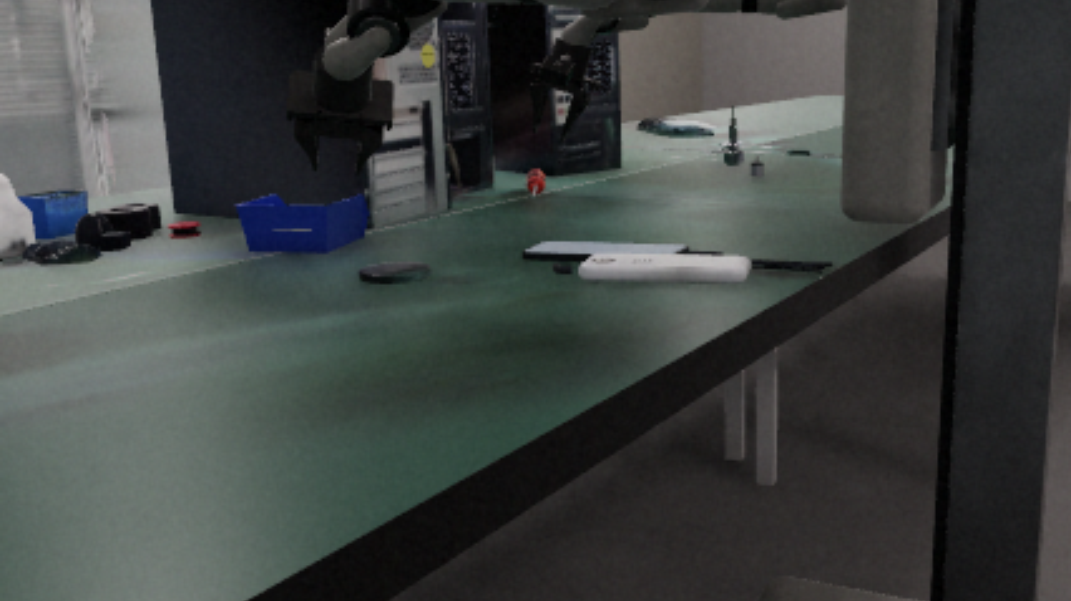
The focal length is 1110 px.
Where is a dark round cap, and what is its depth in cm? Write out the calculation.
Position in the image: (403, 270)
Endpoints: (360, 272), (431, 272)
Size in pixels = 431 - 360 = 71 px
Physical size: about 6.8 cm
Distance = focal length * physical size / size in pixels = 1110 * 6.8 / 71 = 106.3 cm
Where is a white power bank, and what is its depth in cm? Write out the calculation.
Position in the image: (725, 267)
Endpoints: (578, 269), (751, 269)
Size in pixels = 751 - 578 = 173 px
Physical size: about 16.6 cm
Distance = focal length * physical size / size in pixels = 1110 * 16.6 / 173 = 106.5 cm
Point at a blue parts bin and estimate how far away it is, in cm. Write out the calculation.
Position in the image: (257, 215)
Endpoints: (241, 223), (366, 223)
Size in pixels = 366 - 241 = 125 px
Physical size: about 14.2 cm
Distance = focal length * physical size / size in pixels = 1110 * 14.2 / 125 = 126.1 cm
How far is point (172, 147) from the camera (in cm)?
151.8
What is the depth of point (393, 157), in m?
1.414
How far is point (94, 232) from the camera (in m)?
1.280
